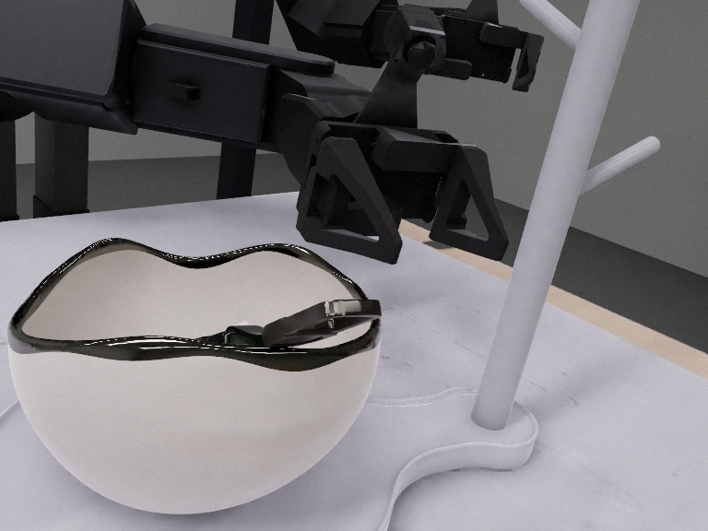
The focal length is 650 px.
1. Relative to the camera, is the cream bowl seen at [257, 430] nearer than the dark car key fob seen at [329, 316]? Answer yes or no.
No
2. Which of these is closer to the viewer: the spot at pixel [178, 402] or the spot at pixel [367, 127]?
Looks like the spot at pixel [178, 402].
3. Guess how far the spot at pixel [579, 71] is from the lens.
Looks like 27.0 cm.
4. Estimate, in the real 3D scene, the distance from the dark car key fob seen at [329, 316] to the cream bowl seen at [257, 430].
Around 5.5 cm, point to point.
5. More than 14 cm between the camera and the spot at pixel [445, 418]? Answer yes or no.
Yes
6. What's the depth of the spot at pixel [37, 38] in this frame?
The camera is 45.9 cm from the spot at pixel [37, 38].
